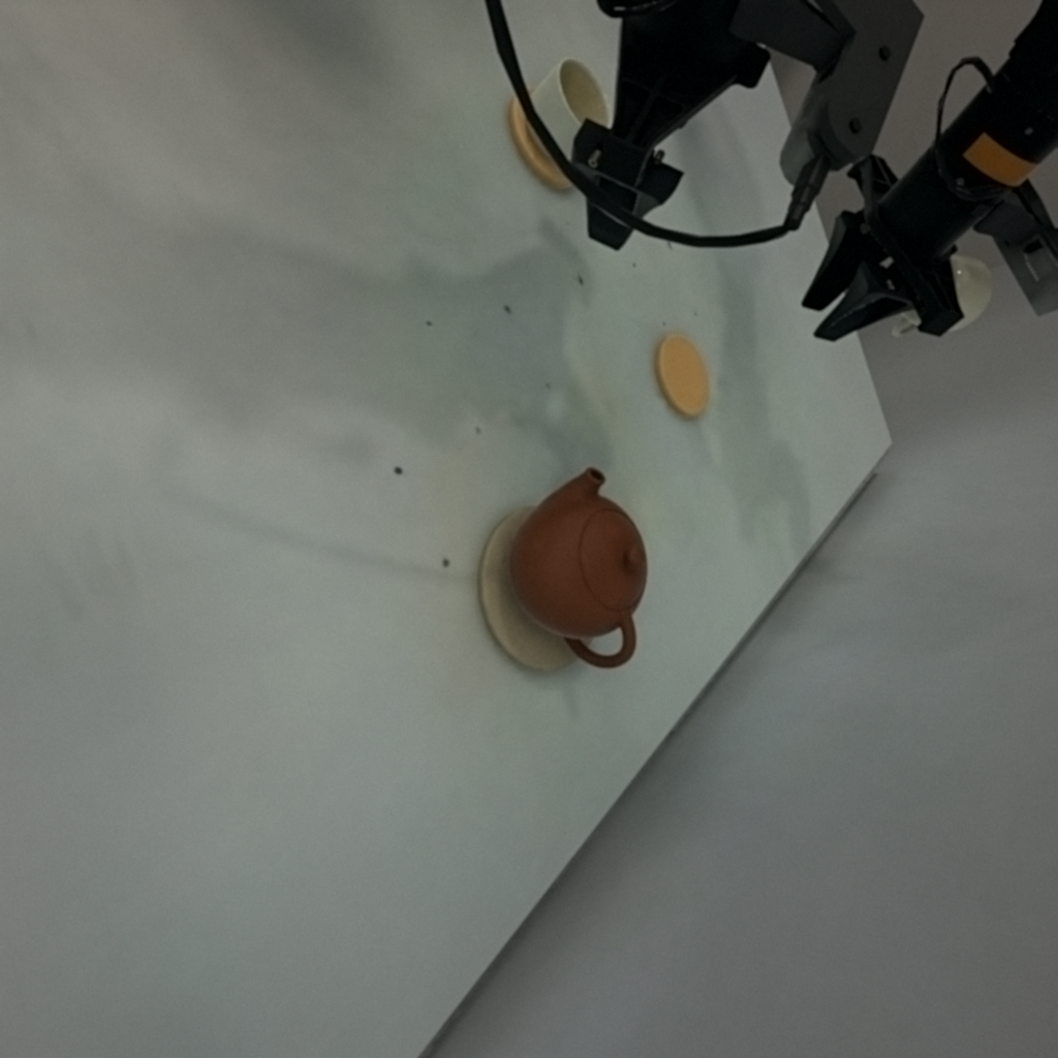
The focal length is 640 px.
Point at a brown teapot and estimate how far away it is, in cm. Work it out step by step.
Pixel: (546, 564)
Endpoints: (539, 504), (634, 653)
Size in pixels = √((634 - 539)² + (653 - 504)²) = 177 px
Actual size ≈ 10.2 cm
Depth = focal length × actual size / size in pixels = 640 × 10.2 / 177 = 36.9 cm
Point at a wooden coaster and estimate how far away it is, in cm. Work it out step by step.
Pixel: (681, 378)
Endpoints: (668, 335), (695, 415)
Size in pixels = √((695 - 668)² + (415 - 335)²) = 84 px
Actual size ≈ 7.2 cm
Depth = focal length × actual size / size in pixels = 640 × 7.2 / 84 = 54.9 cm
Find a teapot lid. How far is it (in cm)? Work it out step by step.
Pixel: (605, 545)
Endpoints: (612, 511), (612, 609)
Size in pixels = 609 - 511 = 98 px
Actual size ≈ 5.6 cm
Depth = focal length × actual size / size in pixels = 640 × 5.6 / 98 = 36.6 cm
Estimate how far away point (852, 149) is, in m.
0.254
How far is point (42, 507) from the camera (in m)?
0.247
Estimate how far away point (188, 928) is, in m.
0.259
